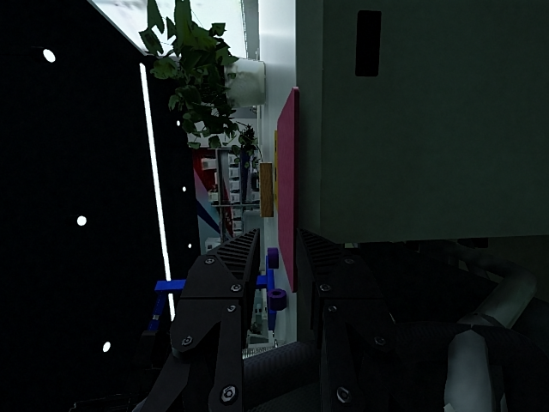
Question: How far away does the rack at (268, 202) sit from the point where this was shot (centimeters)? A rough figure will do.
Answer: 49

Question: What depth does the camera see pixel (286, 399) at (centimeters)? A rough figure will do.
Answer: 22

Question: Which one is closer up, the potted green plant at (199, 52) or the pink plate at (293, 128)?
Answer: pink plate

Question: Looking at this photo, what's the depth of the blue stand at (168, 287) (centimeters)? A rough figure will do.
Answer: 56

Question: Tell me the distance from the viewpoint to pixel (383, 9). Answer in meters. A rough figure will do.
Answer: 0.19

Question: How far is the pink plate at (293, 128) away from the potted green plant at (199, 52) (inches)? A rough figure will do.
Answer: 24

